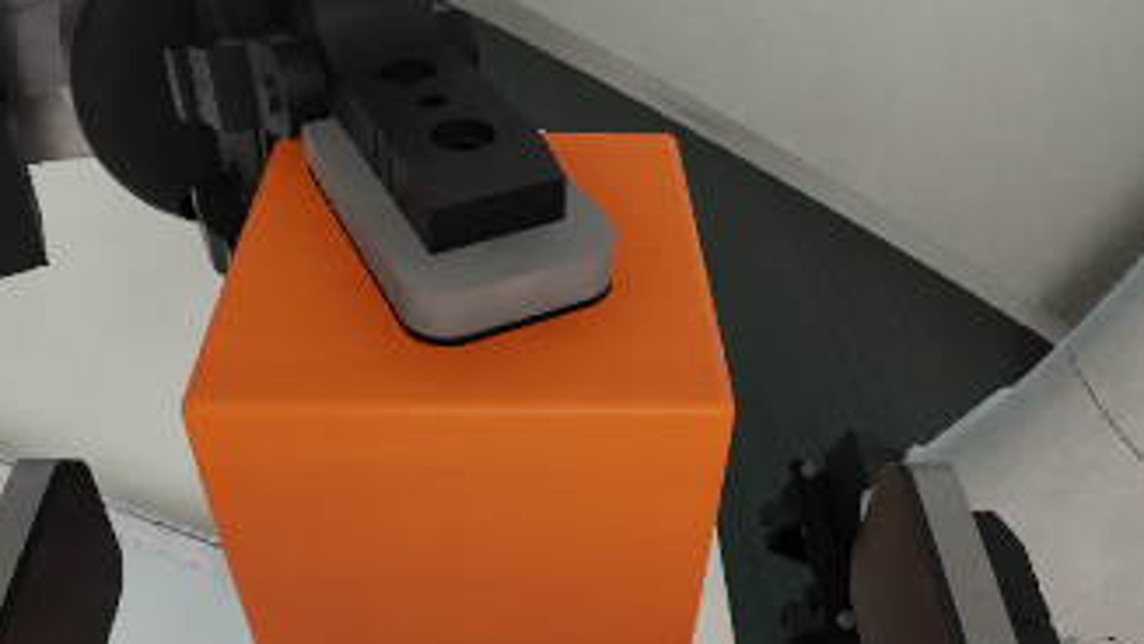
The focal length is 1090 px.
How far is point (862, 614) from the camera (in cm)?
11.5
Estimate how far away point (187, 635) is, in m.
0.376
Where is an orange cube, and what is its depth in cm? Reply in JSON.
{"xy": [547, 589], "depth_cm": 10.9}
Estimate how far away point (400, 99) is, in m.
0.111
